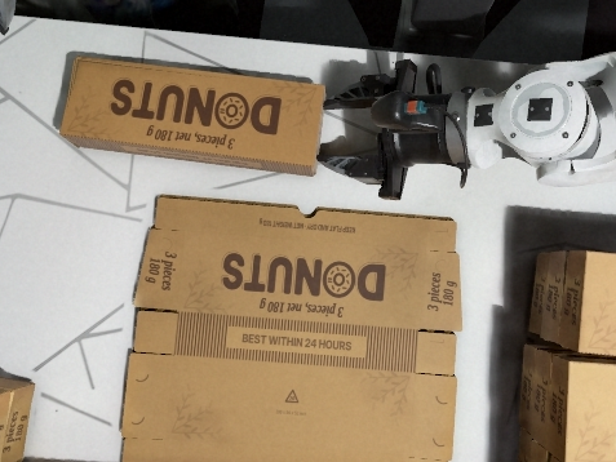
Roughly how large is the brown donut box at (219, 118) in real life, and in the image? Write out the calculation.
Physical size ≈ 28.3 cm
Opposite edges: (67, 99), (321, 131)
Size in pixels = sqrt((321 - 67)^2 + (131 - 99)^2) = 256 px
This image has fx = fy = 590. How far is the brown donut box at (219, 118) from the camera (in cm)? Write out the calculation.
Distance = focal length * physical size / size in pixels = 590 * 28.3 / 256 = 65.2 cm
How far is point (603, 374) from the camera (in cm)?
54.2
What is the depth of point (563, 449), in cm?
54.2
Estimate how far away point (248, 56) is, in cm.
71.6
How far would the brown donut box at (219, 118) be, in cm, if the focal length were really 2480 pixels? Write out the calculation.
Distance = focal length * physical size / size in pixels = 2480 * 28.3 / 256 = 274.2 cm
